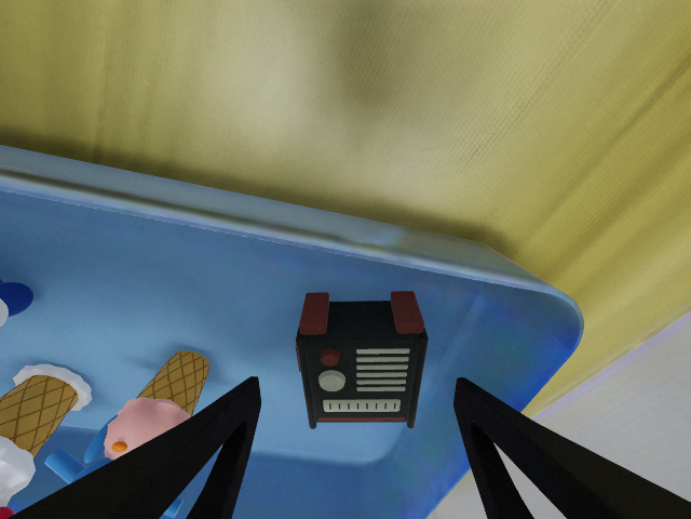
The distance from the camera to the surface at x=541, y=329 is 3.6 inches.
Of the surface at x=574, y=471 and the surface at x=518, y=362, the shallower in depth is the surface at x=574, y=471.
Depth comparison of the surface at x=499, y=433 and the surface at x=256, y=333: the farther is the surface at x=256, y=333.
The surface at x=220, y=207 is at a depth of 3.0 inches.
